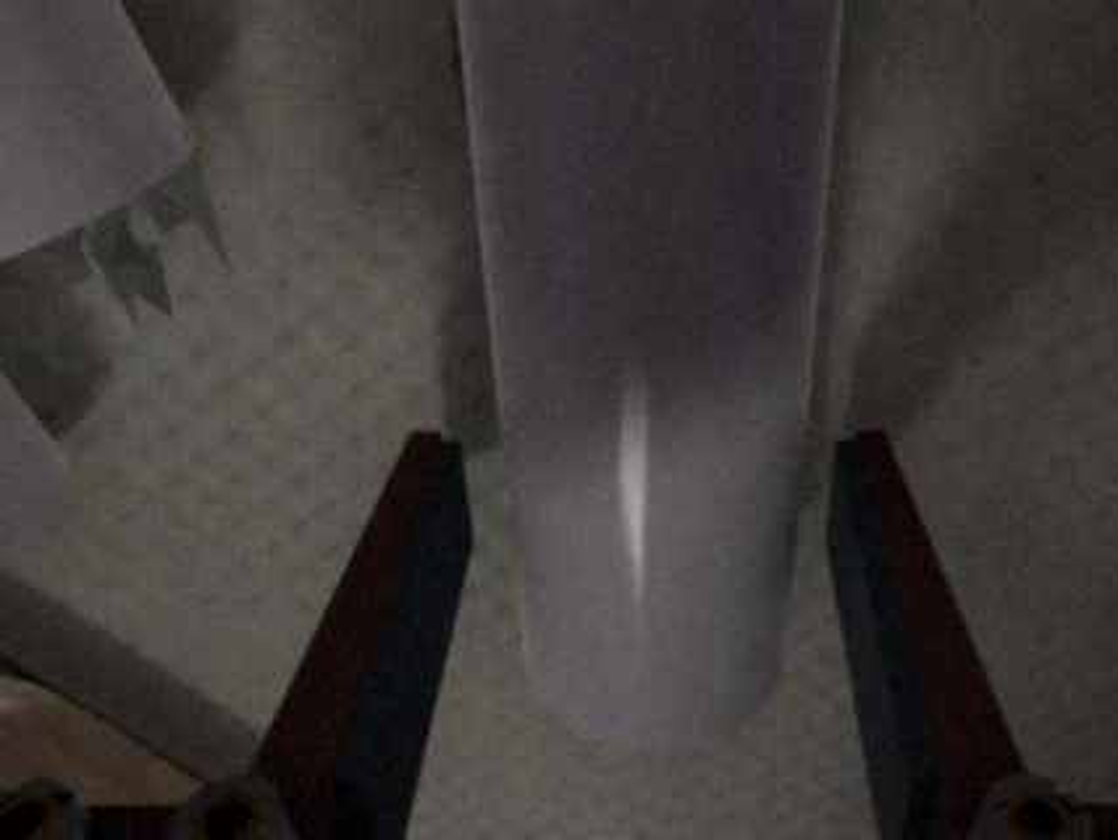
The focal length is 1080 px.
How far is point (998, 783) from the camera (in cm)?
9.9
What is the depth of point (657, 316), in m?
0.113
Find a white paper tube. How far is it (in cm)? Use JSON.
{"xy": [694, 240], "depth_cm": 10.9}
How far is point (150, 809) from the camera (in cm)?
10.2
